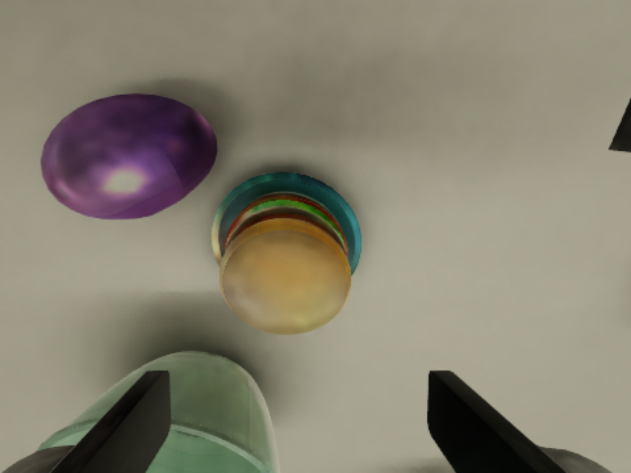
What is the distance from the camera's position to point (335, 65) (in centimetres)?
14.8

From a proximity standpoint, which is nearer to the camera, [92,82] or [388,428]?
[92,82]

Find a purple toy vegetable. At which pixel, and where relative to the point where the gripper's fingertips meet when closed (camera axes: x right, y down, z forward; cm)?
[157,133], offset (-6.2, -9.8, 0.6)

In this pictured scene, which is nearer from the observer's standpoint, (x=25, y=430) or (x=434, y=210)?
(x=434, y=210)

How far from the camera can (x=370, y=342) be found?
22.3cm

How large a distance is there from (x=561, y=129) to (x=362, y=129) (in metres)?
0.125

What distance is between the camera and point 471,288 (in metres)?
0.213

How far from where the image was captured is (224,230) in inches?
6.34

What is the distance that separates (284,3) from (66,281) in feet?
0.801

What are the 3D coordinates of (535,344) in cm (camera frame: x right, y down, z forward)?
(18.5, 9.3, 24.0)

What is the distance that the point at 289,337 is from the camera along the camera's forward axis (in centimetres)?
21.4

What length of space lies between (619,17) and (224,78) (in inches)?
8.72

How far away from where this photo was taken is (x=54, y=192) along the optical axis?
4.06 inches

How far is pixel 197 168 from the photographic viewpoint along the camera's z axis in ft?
0.404

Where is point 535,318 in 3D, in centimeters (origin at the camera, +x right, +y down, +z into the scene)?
(17.7, 6.8, 23.0)

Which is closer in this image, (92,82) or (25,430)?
(92,82)

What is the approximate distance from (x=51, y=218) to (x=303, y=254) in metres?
0.189

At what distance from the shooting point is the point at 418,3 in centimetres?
14.3
